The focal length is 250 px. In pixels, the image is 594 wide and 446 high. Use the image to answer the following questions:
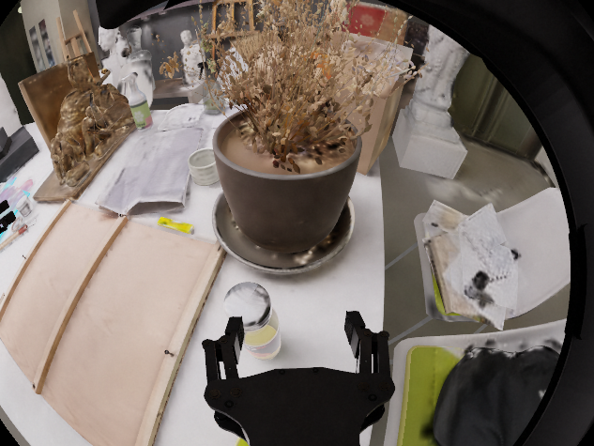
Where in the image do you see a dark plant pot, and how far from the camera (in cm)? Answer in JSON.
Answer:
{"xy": [296, 184], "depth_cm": 28.8}

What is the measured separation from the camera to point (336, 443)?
67 mm

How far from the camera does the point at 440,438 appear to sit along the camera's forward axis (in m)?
0.373

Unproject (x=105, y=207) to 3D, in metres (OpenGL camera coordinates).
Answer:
(-0.479, 0.040, -0.485)

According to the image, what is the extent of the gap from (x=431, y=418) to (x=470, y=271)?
491 millimetres

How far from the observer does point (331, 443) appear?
0.222 feet

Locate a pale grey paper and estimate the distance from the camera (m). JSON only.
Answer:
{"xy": [160, 161], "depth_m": 0.579}

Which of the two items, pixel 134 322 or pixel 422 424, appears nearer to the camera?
pixel 134 322

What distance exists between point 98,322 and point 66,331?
0.309 feet

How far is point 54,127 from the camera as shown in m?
0.501

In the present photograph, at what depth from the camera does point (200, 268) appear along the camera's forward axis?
0.420 metres

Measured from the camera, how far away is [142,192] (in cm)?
49.2

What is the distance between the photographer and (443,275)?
0.712 m

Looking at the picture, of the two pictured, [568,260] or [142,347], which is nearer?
[142,347]

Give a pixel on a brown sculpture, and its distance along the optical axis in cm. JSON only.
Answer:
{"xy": [63, 90], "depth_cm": 48.9}

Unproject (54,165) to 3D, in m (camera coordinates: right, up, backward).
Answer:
(-0.741, 0.174, -0.477)

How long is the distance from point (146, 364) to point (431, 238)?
0.907 m

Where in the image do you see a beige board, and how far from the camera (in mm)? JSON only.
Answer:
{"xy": [129, 318], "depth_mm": 342}

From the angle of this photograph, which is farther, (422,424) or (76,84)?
(76,84)

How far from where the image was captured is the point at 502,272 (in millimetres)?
653

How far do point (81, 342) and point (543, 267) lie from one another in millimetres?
1353
